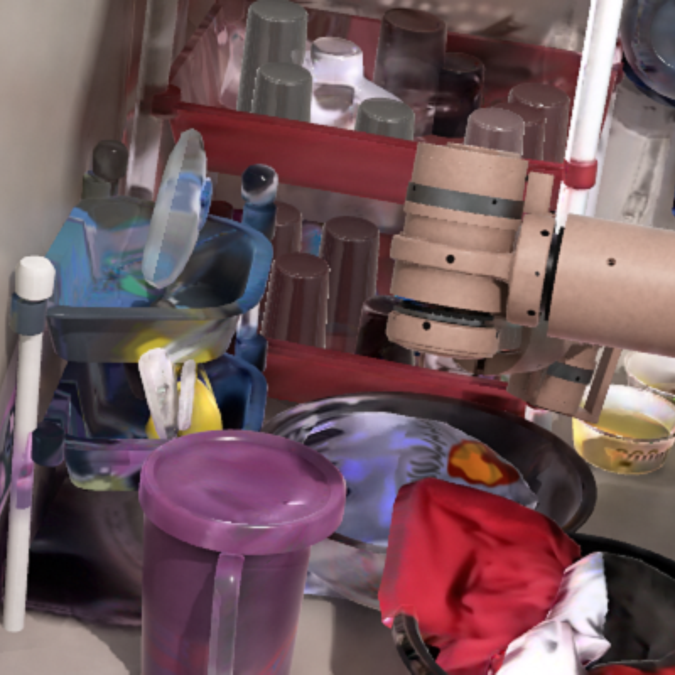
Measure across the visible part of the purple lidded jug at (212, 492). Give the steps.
Physical size ~ 16.5 cm
Opposite edges: (138, 492), (345, 492)
Apparent size = 345 - 138 = 207 px
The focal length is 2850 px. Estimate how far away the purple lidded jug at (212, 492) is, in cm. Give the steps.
Distance from the camera = focal length * physical size / apparent size = 2850 * 16.5 / 207 = 227.2 cm
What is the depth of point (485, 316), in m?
2.113
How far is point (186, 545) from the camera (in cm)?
226.1
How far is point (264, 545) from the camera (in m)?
2.238
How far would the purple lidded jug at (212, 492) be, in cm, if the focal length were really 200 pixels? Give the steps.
Distance from the camera = focal length * physical size / apparent size = 200 * 16.5 / 207 = 15.9 cm
